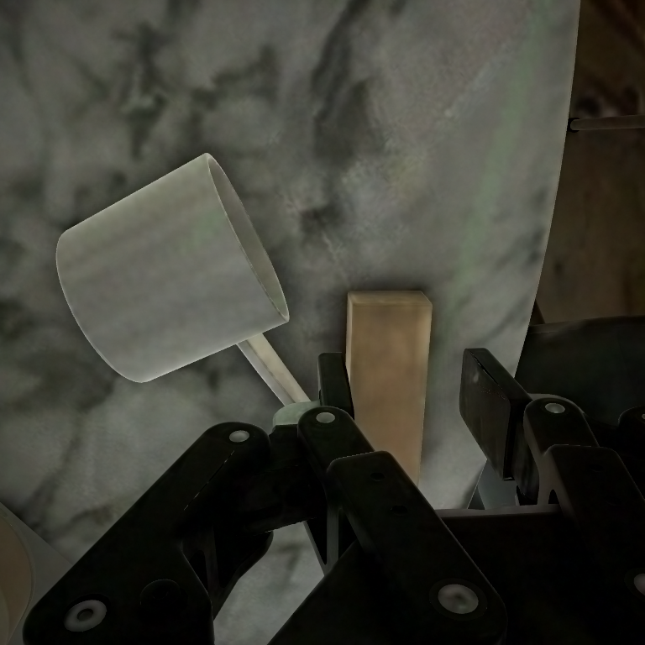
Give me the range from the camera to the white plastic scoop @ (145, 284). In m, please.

0.138 meters

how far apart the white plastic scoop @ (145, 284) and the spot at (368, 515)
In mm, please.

80 millimeters

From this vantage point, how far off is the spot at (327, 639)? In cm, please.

7.4 centimeters

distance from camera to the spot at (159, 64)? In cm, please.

16.4 centimeters

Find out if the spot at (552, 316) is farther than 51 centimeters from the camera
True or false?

true

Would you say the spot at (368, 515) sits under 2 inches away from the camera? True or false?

false

